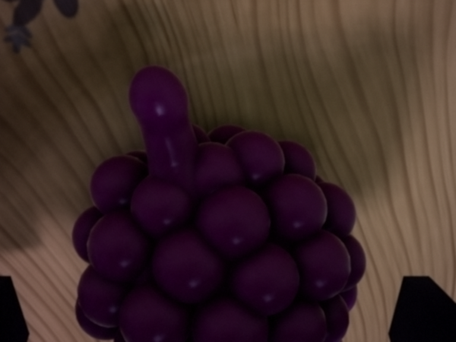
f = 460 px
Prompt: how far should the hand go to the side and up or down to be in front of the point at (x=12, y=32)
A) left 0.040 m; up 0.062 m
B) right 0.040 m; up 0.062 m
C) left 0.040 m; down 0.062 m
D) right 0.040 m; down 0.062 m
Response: A) left 0.040 m; up 0.062 m

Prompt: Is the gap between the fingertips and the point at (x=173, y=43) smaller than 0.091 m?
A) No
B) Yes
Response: B) Yes

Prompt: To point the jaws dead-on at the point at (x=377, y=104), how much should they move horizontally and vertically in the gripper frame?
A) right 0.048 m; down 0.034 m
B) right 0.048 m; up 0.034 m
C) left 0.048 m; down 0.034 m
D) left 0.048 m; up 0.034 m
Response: B) right 0.048 m; up 0.034 m

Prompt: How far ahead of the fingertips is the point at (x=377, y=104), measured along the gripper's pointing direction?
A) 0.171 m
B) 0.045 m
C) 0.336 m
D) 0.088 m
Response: B) 0.045 m

